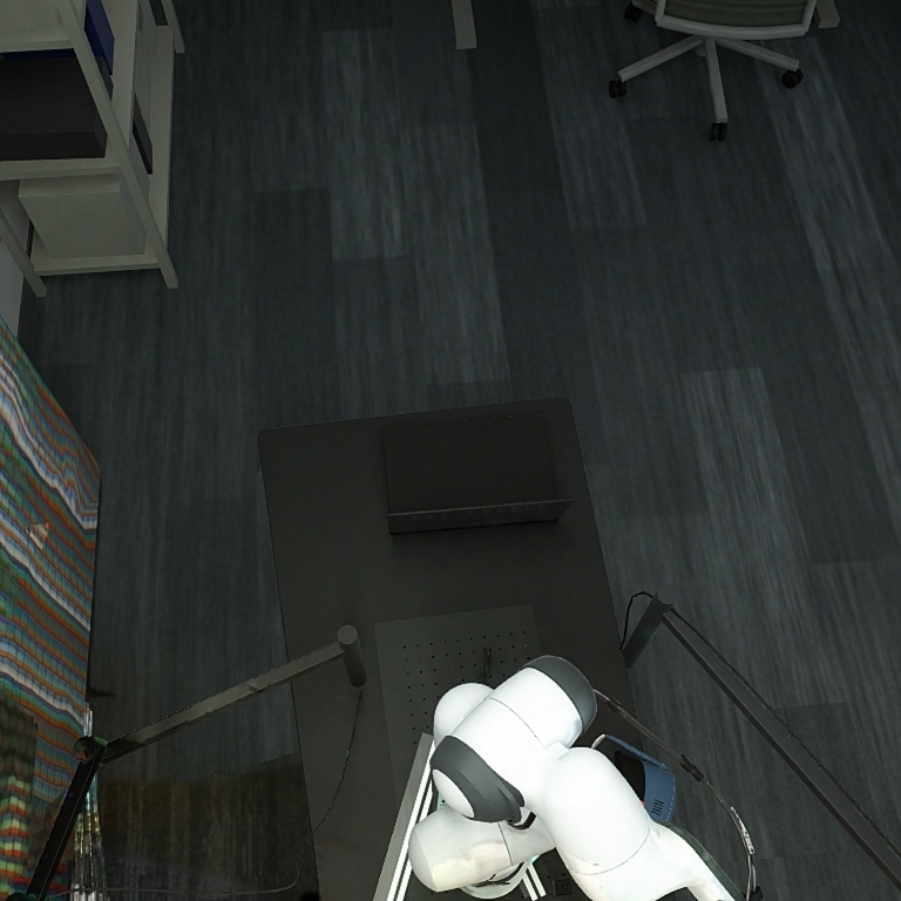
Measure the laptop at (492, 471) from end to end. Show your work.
Real size ≈ 33.8 cm
Edges: (386, 481), (551, 467)
Size in pixels = √((551 - 386)² + (481 - 467)²) = 166 px
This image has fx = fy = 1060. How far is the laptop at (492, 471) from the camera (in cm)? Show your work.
Depth = focal length × real size / size in pixels = 1060 × 33.8 / 166 = 215.8 cm
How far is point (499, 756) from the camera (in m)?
1.17
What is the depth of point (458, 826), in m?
1.45
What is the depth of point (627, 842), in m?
1.15
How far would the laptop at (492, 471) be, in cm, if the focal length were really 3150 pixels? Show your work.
Depth = focal length × real size / size in pixels = 3150 × 33.8 / 166 = 641.4 cm
